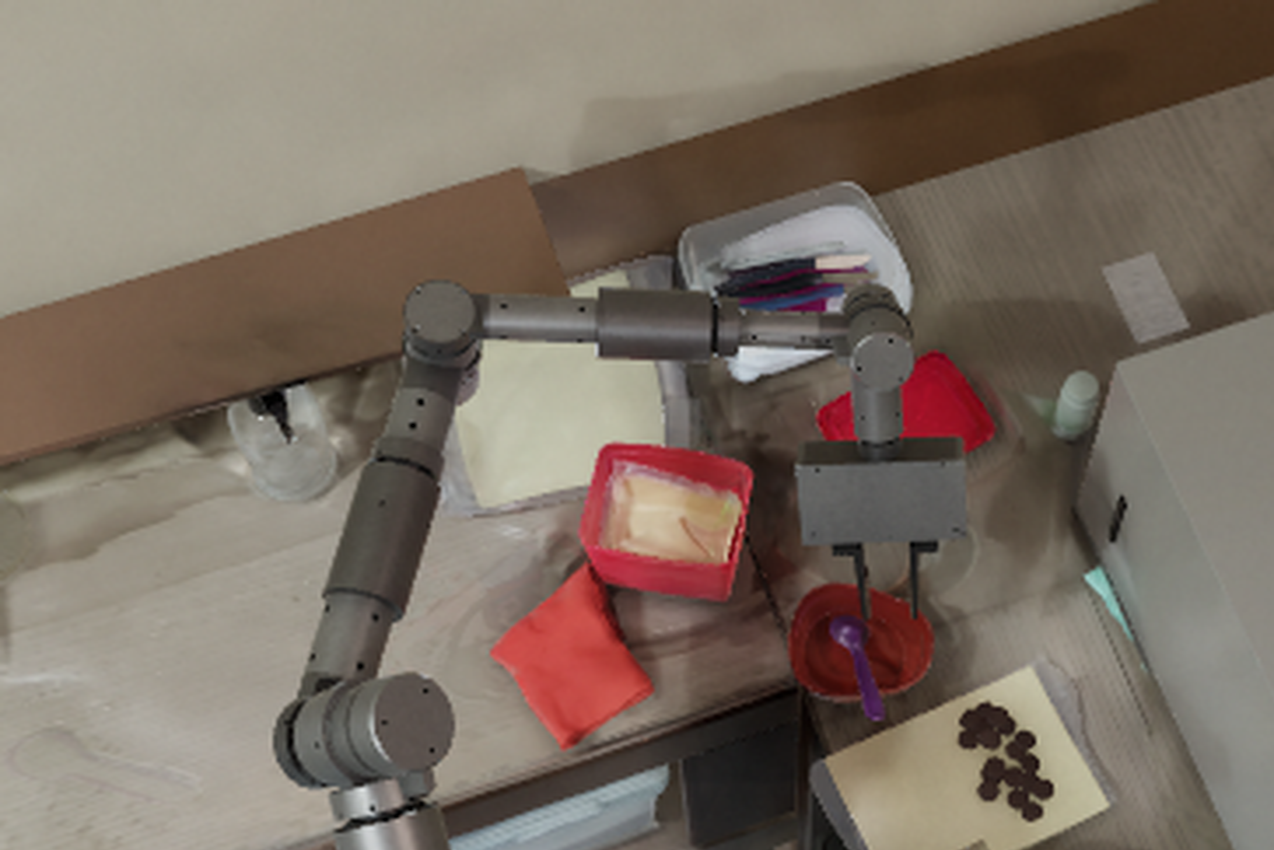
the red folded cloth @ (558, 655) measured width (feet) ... 0.4
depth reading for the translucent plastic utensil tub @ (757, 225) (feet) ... 8.1
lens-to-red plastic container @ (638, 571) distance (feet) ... 7.5
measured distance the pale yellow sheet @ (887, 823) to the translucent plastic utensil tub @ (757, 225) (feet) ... 2.2
